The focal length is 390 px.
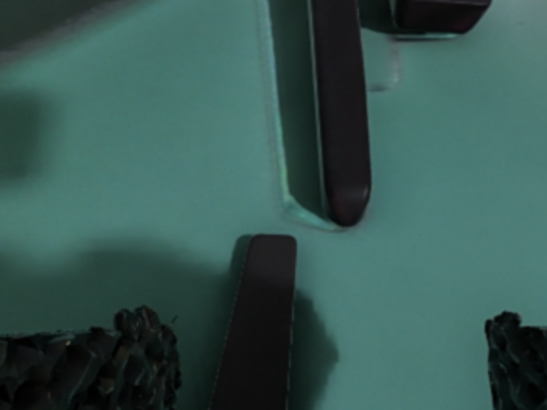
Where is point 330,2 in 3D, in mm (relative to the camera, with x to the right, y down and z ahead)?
(25, -87, 166)

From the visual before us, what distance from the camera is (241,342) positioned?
10.0cm

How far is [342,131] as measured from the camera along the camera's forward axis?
5.09 inches

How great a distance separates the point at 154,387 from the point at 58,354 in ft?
0.09

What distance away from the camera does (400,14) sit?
177mm

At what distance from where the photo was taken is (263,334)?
0.10 metres

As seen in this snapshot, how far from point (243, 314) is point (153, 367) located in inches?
1.69

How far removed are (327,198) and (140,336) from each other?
0.243 feet

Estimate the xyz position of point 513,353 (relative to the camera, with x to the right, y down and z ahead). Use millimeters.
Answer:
(38, 23, 58)

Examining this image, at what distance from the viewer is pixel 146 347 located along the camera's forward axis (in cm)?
6.3

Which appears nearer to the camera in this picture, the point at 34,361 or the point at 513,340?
the point at 34,361

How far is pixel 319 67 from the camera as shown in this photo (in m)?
0.15

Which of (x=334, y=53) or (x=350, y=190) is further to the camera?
(x=334, y=53)

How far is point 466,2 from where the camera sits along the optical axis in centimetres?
16.9

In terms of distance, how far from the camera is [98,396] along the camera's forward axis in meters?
0.05

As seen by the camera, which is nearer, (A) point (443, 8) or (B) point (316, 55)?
(B) point (316, 55)
